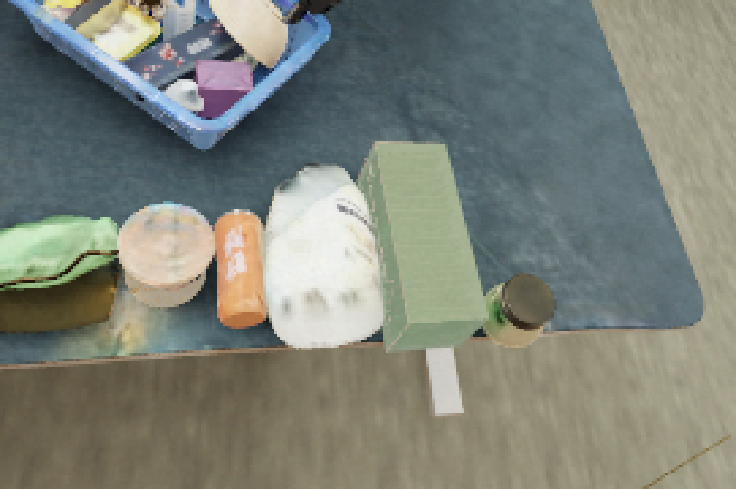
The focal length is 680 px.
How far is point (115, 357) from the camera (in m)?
0.74
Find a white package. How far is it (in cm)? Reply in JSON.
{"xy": [310, 251], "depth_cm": 81.0}
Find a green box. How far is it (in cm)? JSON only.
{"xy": [430, 229], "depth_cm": 81.1}
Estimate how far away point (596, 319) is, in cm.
92.8
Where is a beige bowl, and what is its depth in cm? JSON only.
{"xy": [232, 12], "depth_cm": 85.9}
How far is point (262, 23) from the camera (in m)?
0.87
